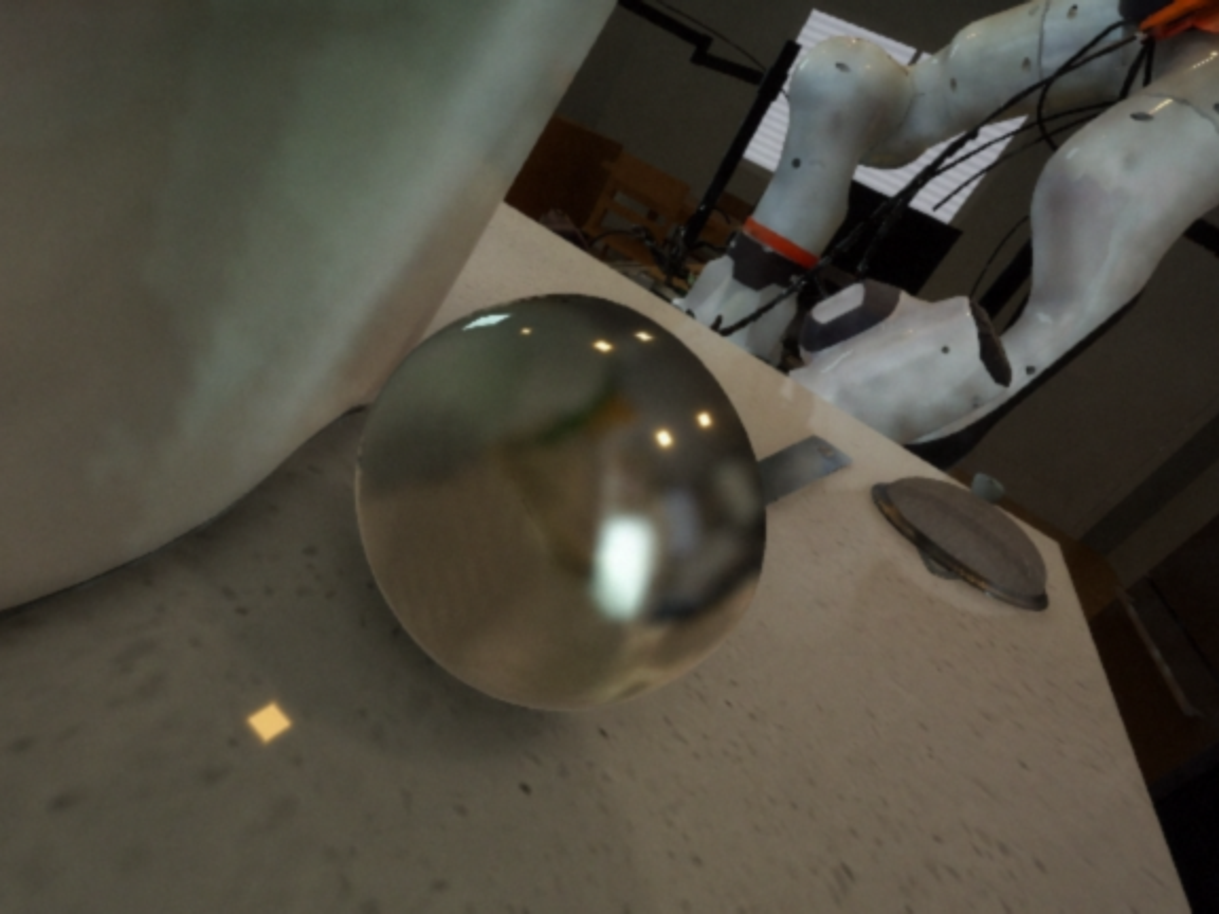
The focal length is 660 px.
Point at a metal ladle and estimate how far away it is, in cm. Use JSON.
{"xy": [566, 521], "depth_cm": 7.9}
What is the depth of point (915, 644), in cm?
19.8
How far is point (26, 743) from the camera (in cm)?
8.2
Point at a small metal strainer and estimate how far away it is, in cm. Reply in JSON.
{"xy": [928, 519], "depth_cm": 26.7}
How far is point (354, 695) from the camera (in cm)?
10.6
